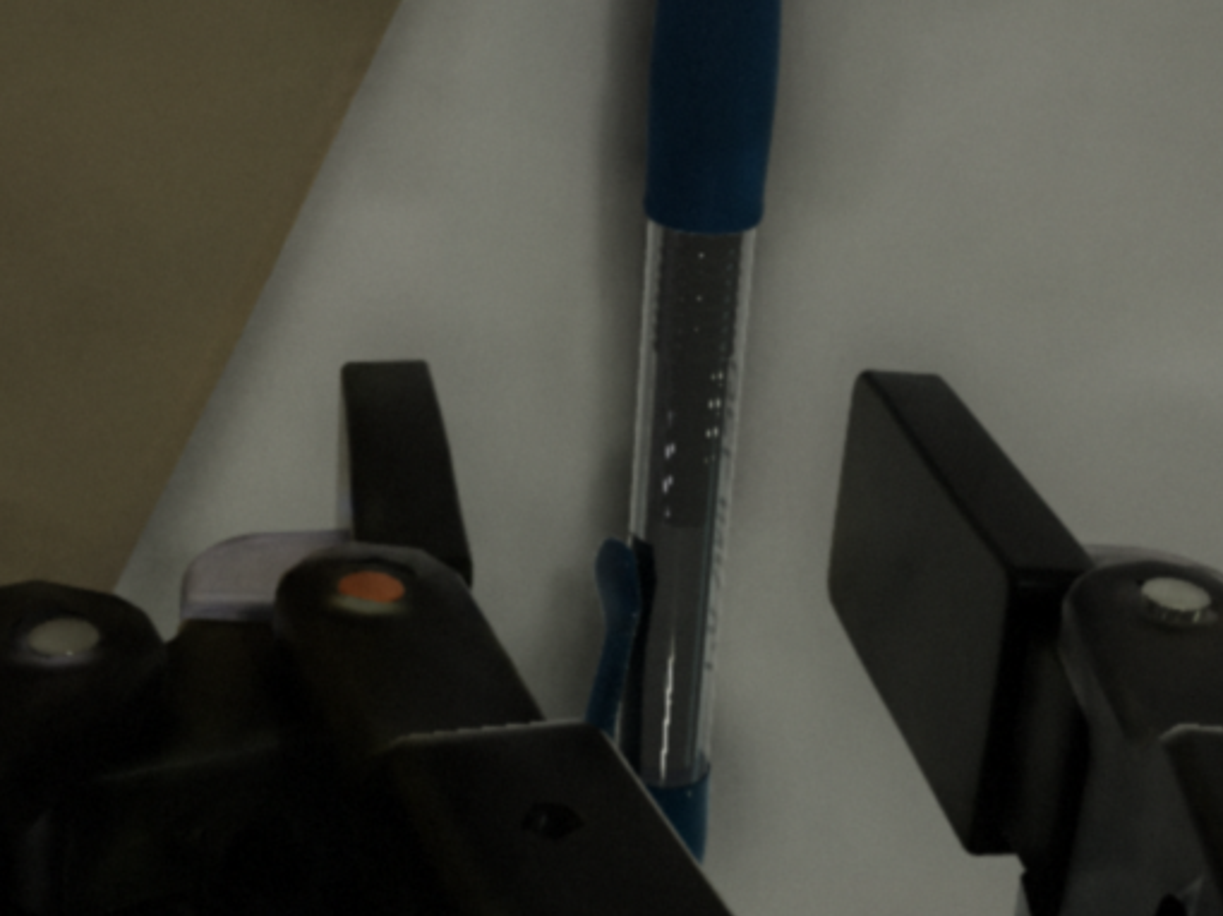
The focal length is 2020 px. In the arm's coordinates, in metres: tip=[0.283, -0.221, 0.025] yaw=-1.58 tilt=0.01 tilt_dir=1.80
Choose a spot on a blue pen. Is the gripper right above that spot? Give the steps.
Blue pen: at (672, 624)
Going straight down, the gripper lands at: (573, 325)
Gap right in the image ≈ 0.010 m
Gap up in the image ≈ -0.028 m
Image right, in the arm's axes = (cos(yaw), sin(yaw)) = (cos(-1.58), sin(-1.58)) = (-0.009, -1.000)
Image up, in the arm's axes = (-sin(yaw), cos(yaw)) = (1.000, -0.009)
Move = gap right × image right + gap up × image up = 0.010 × (-0.009, -1.000) + (-0.028) × (1.000, -0.009) = (-0.028, -0.010) m
Target = tip + move = (0.283, -0.221) + (-0.028, -0.010) = (0.255, -0.231) m
Length of the move = √((-0.028)² + (-0.010)²) = 0.030 m
Lined up (within 0.02 m)? 0.030 ≥ 0.02, so no
